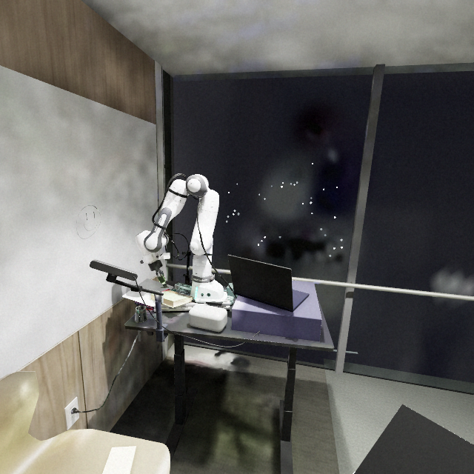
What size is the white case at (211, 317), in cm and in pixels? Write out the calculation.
Actual size ≈ 20.0 cm
Opposite edges: (188, 313), (227, 321)
Apparent size = √((227 − 188)² + (321 − 313)²) = 40 px
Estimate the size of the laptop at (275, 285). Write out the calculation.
Actual size ≈ 46.1 cm
Opposite edges: (230, 271), (308, 296)
Apparent size = √((308 − 230)² + (296 − 271)²) = 82 px
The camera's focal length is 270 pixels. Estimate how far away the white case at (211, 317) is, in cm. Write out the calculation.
Depth = focal length × actual size / apparent size = 270 × 20.0 / 40 = 135.0 cm
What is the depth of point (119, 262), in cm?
182.0
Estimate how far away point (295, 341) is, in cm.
132.4
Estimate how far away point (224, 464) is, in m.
1.680
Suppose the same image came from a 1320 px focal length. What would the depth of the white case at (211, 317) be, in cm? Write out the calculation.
Depth = focal length × actual size / apparent size = 1320 × 20.0 / 40 = 660.0 cm
